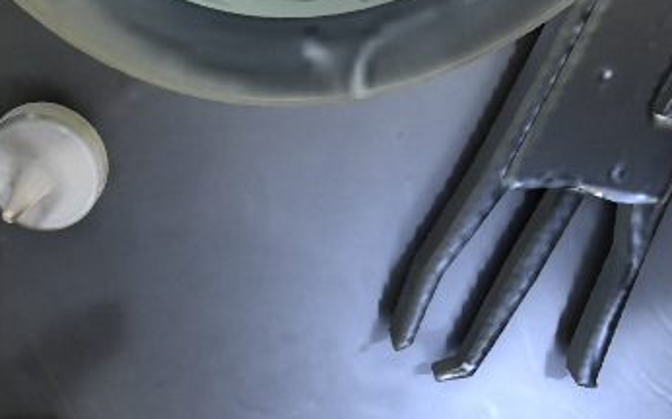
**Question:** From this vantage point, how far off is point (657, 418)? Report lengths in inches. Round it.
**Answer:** 14

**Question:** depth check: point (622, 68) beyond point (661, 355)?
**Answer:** No

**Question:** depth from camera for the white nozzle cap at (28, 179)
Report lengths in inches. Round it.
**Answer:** 10

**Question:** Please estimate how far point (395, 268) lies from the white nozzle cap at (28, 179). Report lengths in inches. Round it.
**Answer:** 5

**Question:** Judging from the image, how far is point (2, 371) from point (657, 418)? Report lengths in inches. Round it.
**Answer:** 11

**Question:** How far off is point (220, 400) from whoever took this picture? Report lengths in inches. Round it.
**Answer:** 13

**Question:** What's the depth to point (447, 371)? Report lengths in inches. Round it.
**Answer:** 12

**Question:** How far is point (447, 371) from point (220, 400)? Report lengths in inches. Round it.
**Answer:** 4

